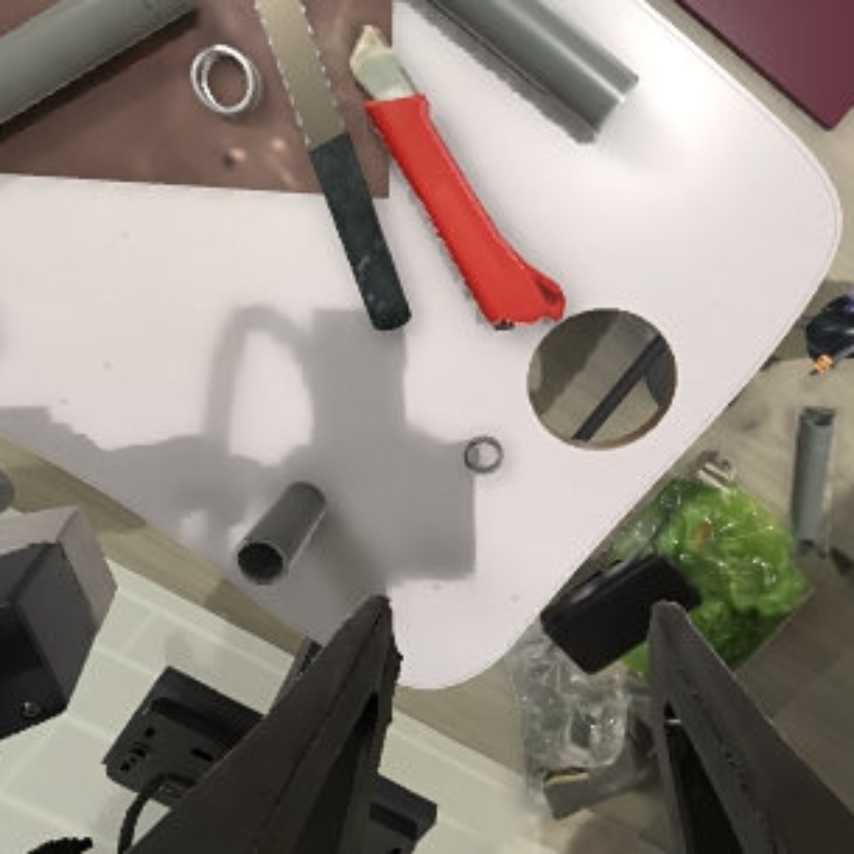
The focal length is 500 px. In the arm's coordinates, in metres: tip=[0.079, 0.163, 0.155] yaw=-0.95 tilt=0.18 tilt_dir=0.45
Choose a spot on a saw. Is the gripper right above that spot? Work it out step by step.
Saw: at (340, 161)
Where the gripper would land: (512, 362)
Offset right in the image ≈ -0.078 m
Offset up in the image ≈ 0.095 m
Image right, in the arm's axes = (cos(yaw), sin(yaw)) = (cos(-0.95), sin(-0.95)) = (0.582, -0.813)
Image up, in the arm's axes = (-sin(yaw), cos(yaw)) = (0.813, 0.582)
Move = offset right · image right + offset up · image up = -0.078 · (0.582, -0.813) + 0.095 · (0.813, 0.582) = (0.032, 0.119) m
New position = tip + move = (0.079, 0.163) + (0.032, 0.119) = (0.111, 0.282) m
Length of the move = √(0.032² + 0.119²) = 0.123 m
Lined up (within 0.02 m)? 0.123 ≥ 0.02, so no
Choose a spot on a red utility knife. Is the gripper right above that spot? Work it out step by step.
Red utility knife: at (469, 219)
Where the gripper would land: (512, 362)
Offset right in the image ≈ -0.020 m
Offset up in the image ≈ 0.071 m
Image right, in the arm's axes = (cos(yaw), sin(yaw)) = (cos(-0.95), sin(-0.95)) = (0.582, -0.813)
Image up, in the arm's axes = (-sin(yaw), cos(yaw)) = (0.813, 0.582)
Move = offset right · image right + offset up · image up = -0.020 · (0.582, -0.813) + 0.071 · (0.813, 0.582) = (0.046, 0.058) m
New position = tip + move = (0.079, 0.163) + (0.046, 0.058) = (0.125, 0.221) m
Length of the move = √(0.046² + 0.058²) = 0.074 m
Lined up (within 0.02 m)? 0.074 ≥ 0.02, so no
